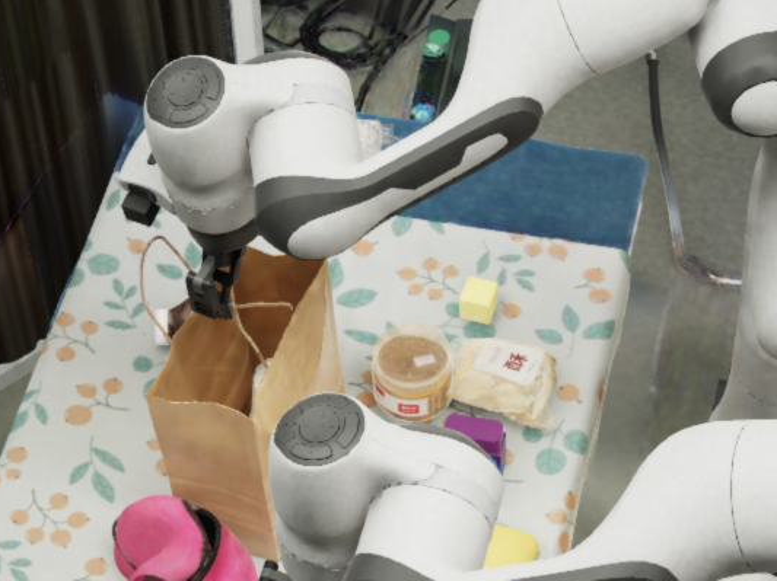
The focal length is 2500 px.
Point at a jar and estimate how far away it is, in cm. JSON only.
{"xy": [411, 412], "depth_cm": 262.9}
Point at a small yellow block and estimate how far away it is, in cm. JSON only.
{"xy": [475, 294], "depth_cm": 270.1}
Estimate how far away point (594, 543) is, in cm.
178.8
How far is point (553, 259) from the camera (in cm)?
276.9
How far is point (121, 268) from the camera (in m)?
2.792
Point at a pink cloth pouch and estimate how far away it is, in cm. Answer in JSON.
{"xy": [181, 540], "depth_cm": 245.0}
